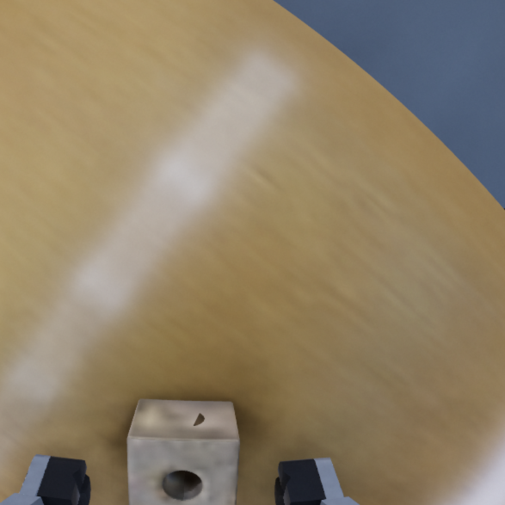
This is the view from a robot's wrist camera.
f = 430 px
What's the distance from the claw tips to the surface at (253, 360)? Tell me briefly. Approximately 41 mm.
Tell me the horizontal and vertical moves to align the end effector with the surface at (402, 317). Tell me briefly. Translate 70 mm to the right and 38 mm up.
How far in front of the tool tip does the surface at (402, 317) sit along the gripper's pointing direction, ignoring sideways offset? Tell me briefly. About 24 mm, forward only.
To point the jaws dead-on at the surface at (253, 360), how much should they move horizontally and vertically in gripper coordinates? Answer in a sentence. It's 21 mm to the right and 27 mm up in the gripper's frame.
